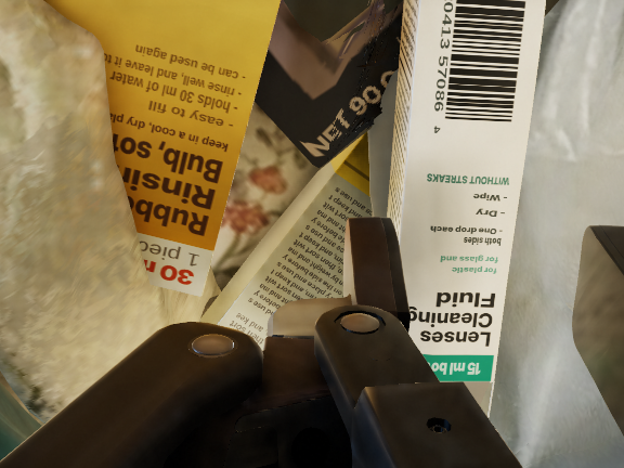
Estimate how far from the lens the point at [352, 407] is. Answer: approximately 0.107 m
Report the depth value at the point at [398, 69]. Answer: approximately 0.250 m
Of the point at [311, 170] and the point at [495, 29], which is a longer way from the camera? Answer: the point at [311, 170]
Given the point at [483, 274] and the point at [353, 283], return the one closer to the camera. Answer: the point at [353, 283]
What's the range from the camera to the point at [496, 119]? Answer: approximately 0.202 m
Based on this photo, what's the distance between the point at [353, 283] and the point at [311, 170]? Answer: approximately 0.149 m
